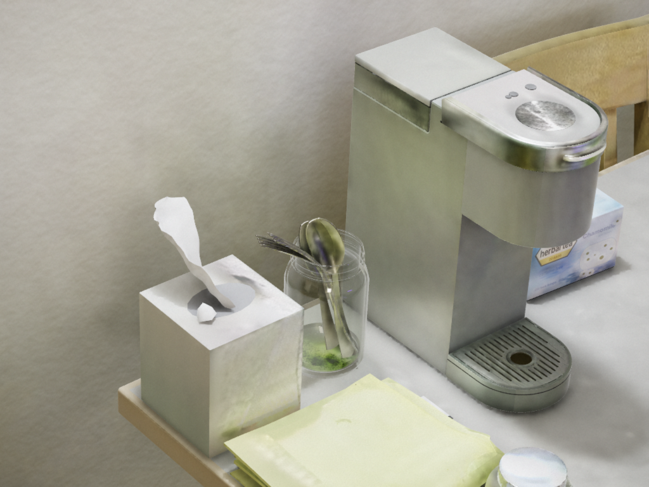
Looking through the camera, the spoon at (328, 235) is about 1.78 m away.
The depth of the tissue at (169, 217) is 1.74 m.
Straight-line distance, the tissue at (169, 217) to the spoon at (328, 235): 0.16 m.
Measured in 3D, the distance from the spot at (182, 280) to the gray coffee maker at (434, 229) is 0.25 m.
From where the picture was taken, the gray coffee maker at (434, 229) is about 1.78 m away.
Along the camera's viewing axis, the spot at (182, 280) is 1.74 m out.
